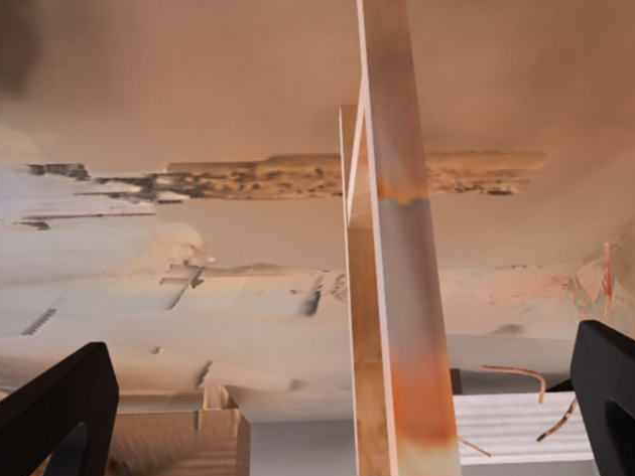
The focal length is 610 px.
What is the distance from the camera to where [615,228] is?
137.1 cm

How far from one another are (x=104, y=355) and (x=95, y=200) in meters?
1.135

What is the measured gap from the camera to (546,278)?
1.682 m

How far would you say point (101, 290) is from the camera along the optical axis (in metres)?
1.671

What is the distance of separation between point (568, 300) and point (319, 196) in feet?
3.575

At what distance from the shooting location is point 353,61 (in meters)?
0.813

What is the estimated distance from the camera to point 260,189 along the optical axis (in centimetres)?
115.1

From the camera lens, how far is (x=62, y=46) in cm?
77.5

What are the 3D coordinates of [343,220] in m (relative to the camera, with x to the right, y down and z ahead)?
(0.056, -0.038, 1.292)

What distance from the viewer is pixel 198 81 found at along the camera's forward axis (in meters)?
0.845

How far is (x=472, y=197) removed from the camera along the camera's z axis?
47.44 inches

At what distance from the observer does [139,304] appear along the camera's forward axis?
1.798m

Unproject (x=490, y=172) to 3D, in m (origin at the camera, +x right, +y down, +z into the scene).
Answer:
(0.322, -0.123, 1.110)

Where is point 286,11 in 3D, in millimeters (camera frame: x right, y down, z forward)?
(-37, -276, 724)

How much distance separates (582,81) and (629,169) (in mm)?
335
